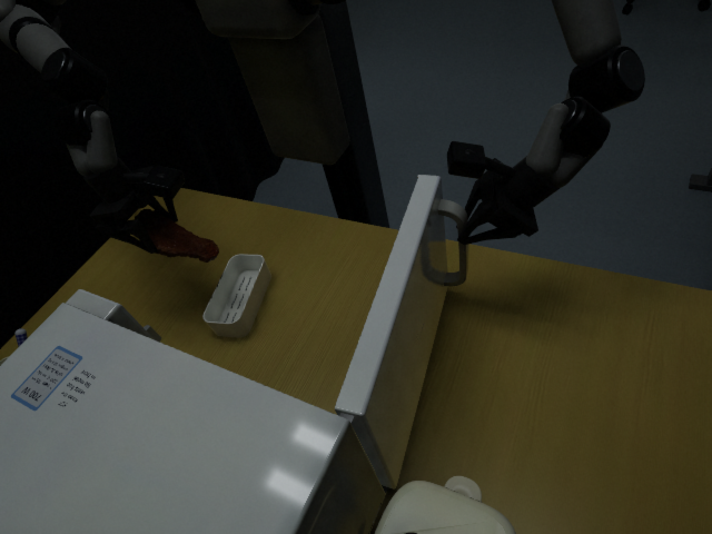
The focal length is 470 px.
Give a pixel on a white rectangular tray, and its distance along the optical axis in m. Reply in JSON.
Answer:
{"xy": [240, 295], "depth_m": 0.896}

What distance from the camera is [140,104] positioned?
1.589 meters

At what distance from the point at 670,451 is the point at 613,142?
1752 mm

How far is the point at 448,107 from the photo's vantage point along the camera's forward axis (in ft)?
7.914

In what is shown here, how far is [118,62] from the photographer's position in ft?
4.883

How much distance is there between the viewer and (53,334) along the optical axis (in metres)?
0.572

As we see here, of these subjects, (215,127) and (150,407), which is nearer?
(150,407)

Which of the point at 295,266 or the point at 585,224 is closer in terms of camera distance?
the point at 295,266

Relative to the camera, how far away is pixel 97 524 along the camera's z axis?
411mm

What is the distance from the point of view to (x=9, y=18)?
0.709 metres

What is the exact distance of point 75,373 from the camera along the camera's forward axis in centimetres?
52.6

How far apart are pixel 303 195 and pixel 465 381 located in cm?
161.4

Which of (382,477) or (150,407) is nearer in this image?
(150,407)

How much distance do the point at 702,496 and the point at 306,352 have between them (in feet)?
1.837

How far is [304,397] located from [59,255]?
1154 mm

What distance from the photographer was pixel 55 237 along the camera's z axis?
56.98 inches

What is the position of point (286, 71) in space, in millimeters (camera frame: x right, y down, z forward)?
(-126, -353, 848)

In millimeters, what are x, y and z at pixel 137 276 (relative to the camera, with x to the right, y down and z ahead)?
(-462, 20, 992)
